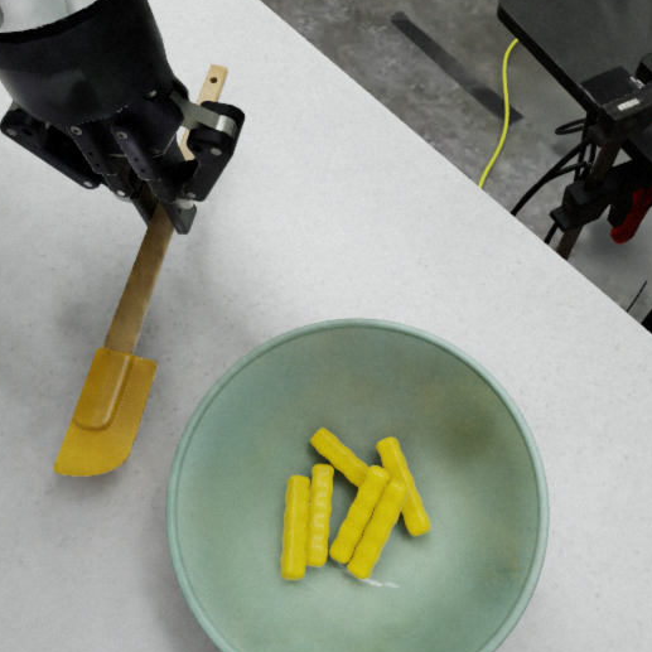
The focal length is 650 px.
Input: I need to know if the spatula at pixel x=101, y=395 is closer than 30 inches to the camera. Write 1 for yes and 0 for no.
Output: 1
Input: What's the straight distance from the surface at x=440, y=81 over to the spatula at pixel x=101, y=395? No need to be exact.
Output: 61 inches
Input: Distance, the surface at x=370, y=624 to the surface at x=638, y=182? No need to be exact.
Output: 17 inches
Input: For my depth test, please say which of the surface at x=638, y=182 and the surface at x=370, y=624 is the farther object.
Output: the surface at x=638, y=182
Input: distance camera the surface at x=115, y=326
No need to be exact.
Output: 15 inches
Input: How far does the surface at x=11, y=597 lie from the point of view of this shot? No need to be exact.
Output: 14 inches
